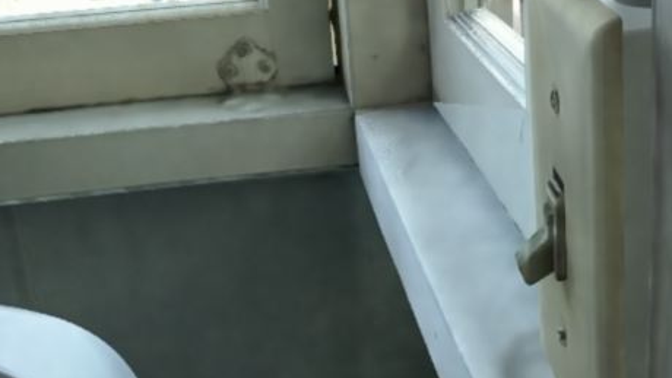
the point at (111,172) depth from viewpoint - 68.4 cm
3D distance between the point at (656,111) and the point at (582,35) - 2.1 cm
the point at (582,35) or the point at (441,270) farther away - the point at (441,270)
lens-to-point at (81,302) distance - 71.4 cm
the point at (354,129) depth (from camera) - 68.4 cm
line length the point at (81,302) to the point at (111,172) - 10.1 cm
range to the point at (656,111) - 18.8 cm
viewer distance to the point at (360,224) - 70.9 cm
